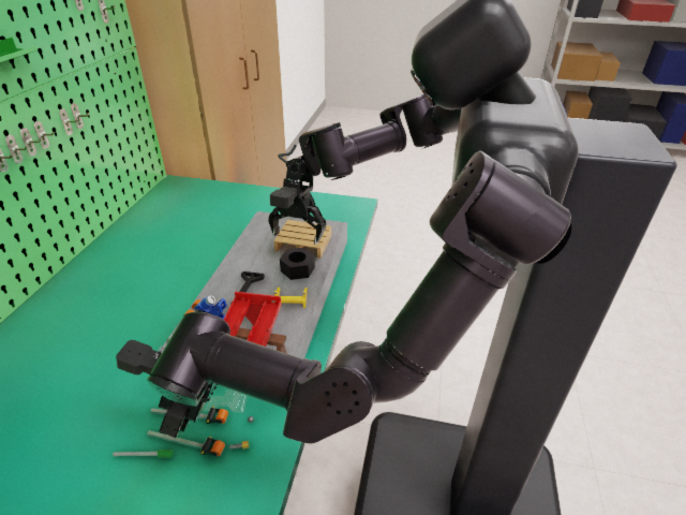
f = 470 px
From where this photo was taken, how far away is the rod roller assembly @ (205, 446)? No need to be exact. Don't use digits. Answer: Ninety-five centimetres
Let me know the depth of the spot at pixel (563, 429). No need to be exact. Don't use digits. Answer: One hundred ninety-four centimetres
Please compute the straight-line distance between the black hexagonal nut @ (297, 269) and the rod roller assembly @ (205, 446). No need to be exact. Don't use digits. Answer: Fifty centimetres
Between the spot at pixel (414, 121) and the spot at pixel (508, 305), which is further from where the shot was taken? Answer: The spot at pixel (414, 121)
